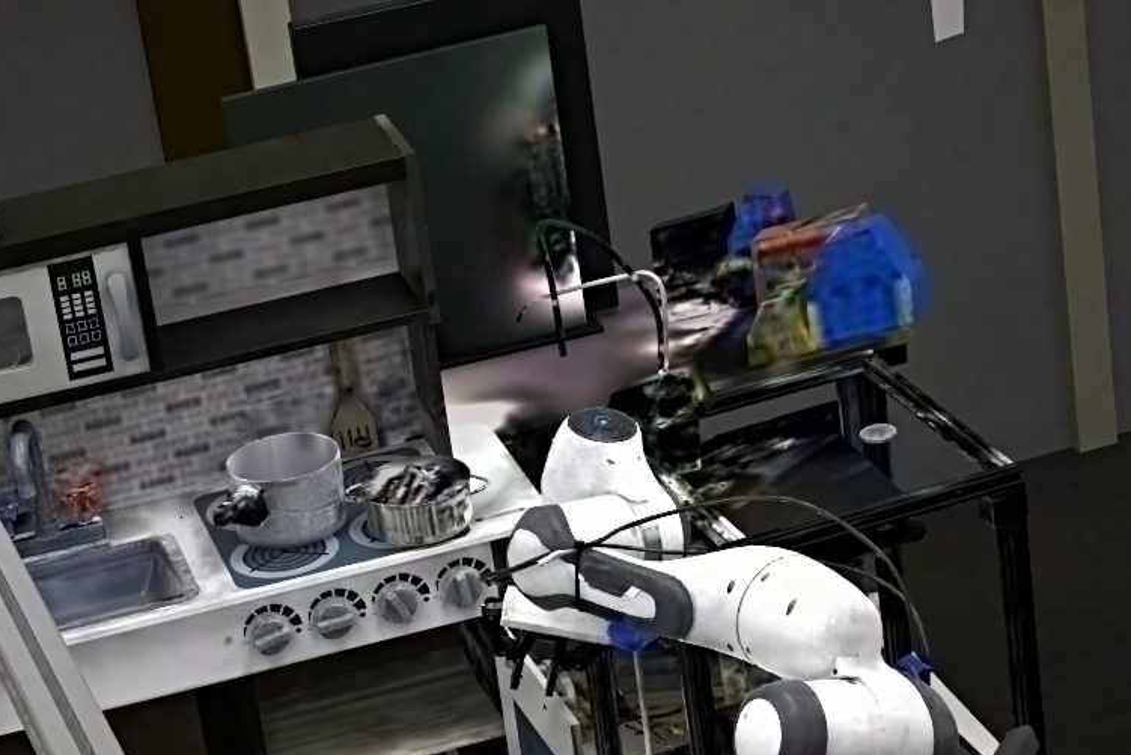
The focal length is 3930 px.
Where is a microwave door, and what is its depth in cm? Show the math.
Pixel: (89, 318)
Edges: (4, 269), (32, 396)
Apparent size = sqrt((32 - 4)^2 + (396 - 269)^2) = 130 px
Real size ≈ 14.4 cm
Distance = focal length * real size / apparent size = 3930 * 14.4 / 130 = 435.3 cm
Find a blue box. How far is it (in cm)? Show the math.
Pixel: (857, 291)
Edges: (847, 224), (875, 334)
Apparent size = sqrt((875 - 847)^2 + (334 - 224)^2) = 114 px
Real size ≈ 13.7 cm
Distance = focal length * real size / apparent size = 3930 * 13.7 / 114 = 472.3 cm
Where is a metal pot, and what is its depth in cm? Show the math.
Pixel: (414, 489)
Edges: (360, 489), (469, 471)
Apparent size = sqrt((469 - 360)^2 + (489 - 471)^2) = 110 px
Real size ≈ 11.9 cm
Distance = focal length * real size / apparent size = 3930 * 11.9 / 110 = 425.2 cm
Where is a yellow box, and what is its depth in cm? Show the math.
Pixel: (770, 335)
Edges: (776, 287), (781, 358)
Apparent size = sqrt((781 - 776)^2 + (358 - 287)^2) = 71 px
Real size ≈ 8.3 cm
Distance = focal length * real size / apparent size = 3930 * 8.3 / 71 = 459.4 cm
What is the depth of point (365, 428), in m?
4.400
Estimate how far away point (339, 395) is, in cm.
437.6
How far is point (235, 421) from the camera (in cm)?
436.2
